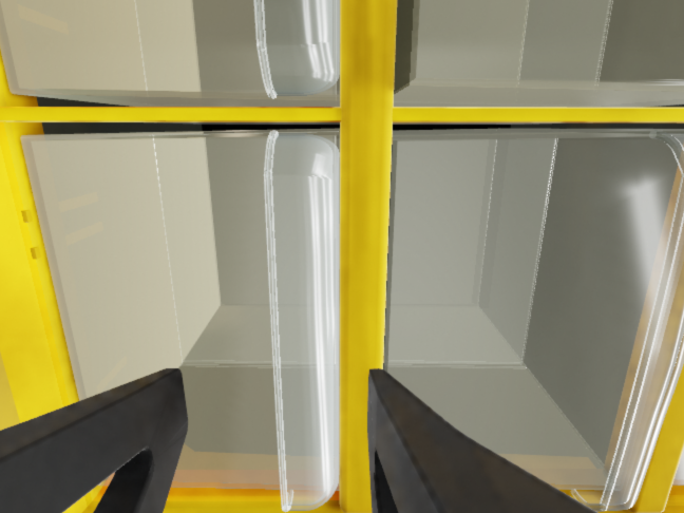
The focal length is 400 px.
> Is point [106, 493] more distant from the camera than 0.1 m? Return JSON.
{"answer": false}
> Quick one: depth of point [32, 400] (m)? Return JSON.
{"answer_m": 0.112}
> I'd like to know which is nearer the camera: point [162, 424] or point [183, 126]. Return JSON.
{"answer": "point [162, 424]"}
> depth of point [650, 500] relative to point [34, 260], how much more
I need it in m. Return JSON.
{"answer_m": 0.022}
